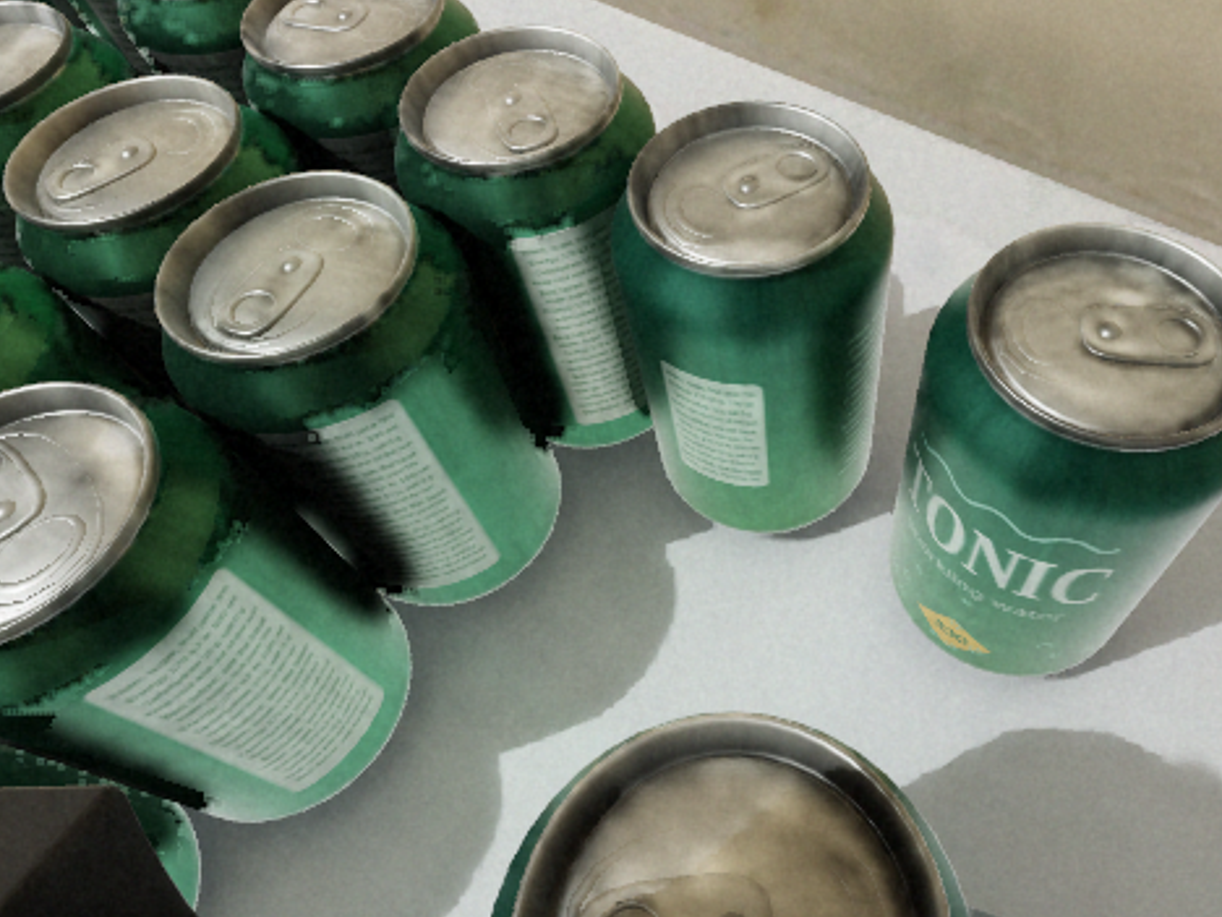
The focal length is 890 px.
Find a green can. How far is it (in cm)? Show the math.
Position in the image: (45, 560)
Edge pixels: (70, 764), (189, 413)
Span in the image = √((189 − 70)² + (764 − 413)²) = 371 px
Actual span ≈ 6.9 cm
Distance from the camera = focal length × actual span / span in the image = 890 × 6.9 / 371 = 16.6 cm
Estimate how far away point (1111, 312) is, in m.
0.172
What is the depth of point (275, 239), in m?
0.195
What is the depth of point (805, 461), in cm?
23.5
